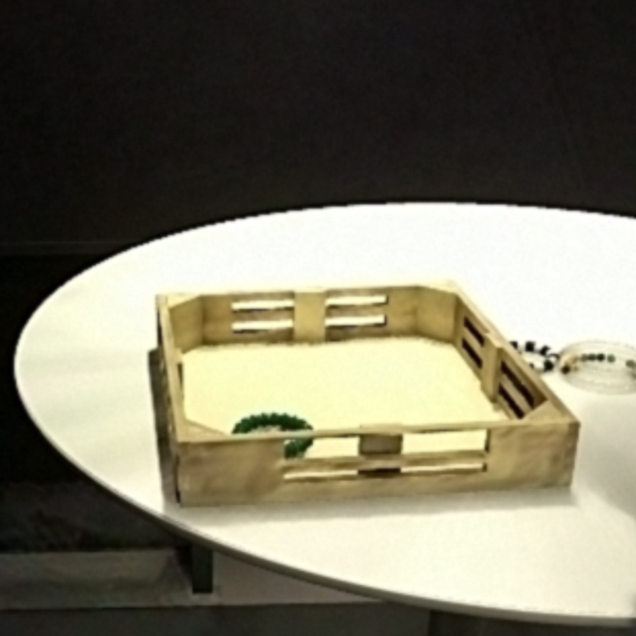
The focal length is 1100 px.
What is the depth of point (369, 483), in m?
0.77
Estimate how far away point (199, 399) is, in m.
0.93
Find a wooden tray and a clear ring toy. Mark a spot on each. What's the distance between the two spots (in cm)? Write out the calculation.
Wooden tray: at (405, 389), depth ≈ 93.5 cm
Clear ring toy: at (592, 352), depth ≈ 96.5 cm
Difference across the image ≈ 17.3 cm
Depth difference = 96.5 - 93.5 = 3.0 cm
Straight-line distance = √(difference across the image² + depth difference²) = √(17.3² + 3.0²) = 17.6 cm
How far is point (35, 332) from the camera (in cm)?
108.1
